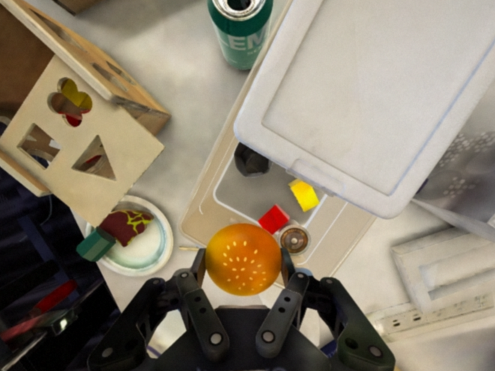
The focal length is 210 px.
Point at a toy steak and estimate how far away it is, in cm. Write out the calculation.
Pixel: (120, 223)
Edges: (114, 211), (140, 233)
Span in the image = sqrt((140 - 114)**2 + (233 - 211)**2) = 34 px
True span ~ 5.6 cm
Depth = focal length * true span / span in the image = 210 * 5.6 / 34 = 34.6 cm
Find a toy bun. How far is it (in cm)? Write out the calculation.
Pixel: (238, 264)
Edges: (205, 259), (281, 259)
Span in the image = 281 - 205 = 76 px
True span ~ 6.7 cm
Depth = focal length * true span / span in the image = 210 * 6.7 / 76 = 18.5 cm
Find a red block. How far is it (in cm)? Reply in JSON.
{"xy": [277, 220], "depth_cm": 32.2}
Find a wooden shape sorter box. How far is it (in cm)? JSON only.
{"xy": [9, 41], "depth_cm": 21.3}
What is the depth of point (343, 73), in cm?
19.6
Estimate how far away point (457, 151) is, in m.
0.290
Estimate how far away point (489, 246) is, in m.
0.344
